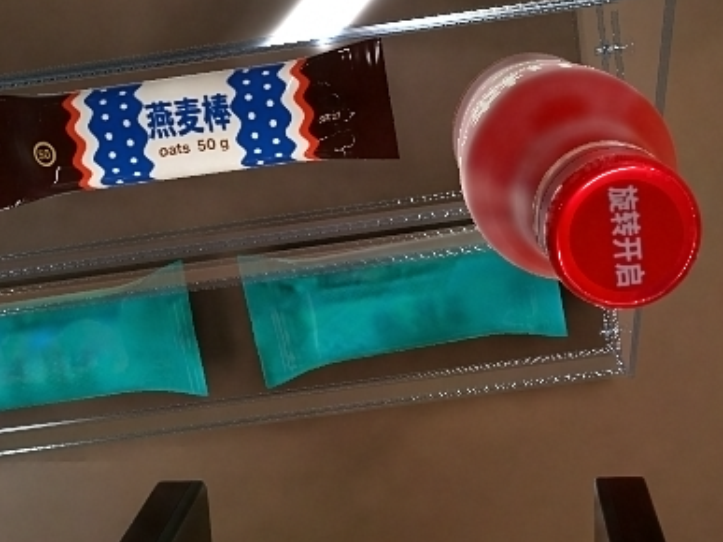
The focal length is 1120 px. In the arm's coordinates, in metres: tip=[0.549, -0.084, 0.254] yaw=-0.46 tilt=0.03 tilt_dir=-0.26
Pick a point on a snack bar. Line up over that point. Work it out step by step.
Snack bar: pixel (75, 135)
Spot straight below the gripper: (419, 259)
Gap right in the image ≈ -0.109 m
Gap up in the image ≈ 0.042 m
Image right, in the arm's axes = (cos(yaw), sin(yaw)) = (cos(-0.46), sin(-0.46)) = (0.896, -0.444)
Image up, in the arm's axes = (-sin(yaw), cos(yaw)) = (0.444, 0.896)
Move = gap right × image right + gap up × image up = -0.109 × (0.896, -0.444) + 0.042 × (0.444, 0.896) = (-0.079, 0.086) m
New position = tip + move = (0.549, -0.084) + (-0.079, 0.086) = (0.470, 0.002) m
Length of the move = √((-0.079)² + 0.086²) = 0.117 m
Lined up before moving (within 0.02 m)? 0.117 ≥ 0.02, so no
